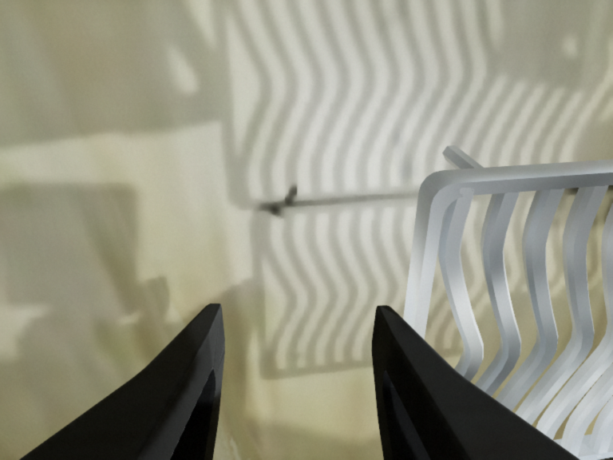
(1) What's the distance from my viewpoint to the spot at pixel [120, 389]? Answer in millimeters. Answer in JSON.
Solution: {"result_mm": 73}
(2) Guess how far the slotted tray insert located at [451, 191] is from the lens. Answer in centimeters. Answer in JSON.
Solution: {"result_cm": 8.5}
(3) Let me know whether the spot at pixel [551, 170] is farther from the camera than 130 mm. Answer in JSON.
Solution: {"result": false}
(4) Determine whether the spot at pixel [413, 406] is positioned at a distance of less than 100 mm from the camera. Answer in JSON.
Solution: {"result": true}
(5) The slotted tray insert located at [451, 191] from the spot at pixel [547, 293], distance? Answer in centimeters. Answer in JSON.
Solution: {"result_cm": 3.5}
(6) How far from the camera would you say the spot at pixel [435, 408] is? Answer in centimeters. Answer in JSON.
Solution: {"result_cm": 7.0}
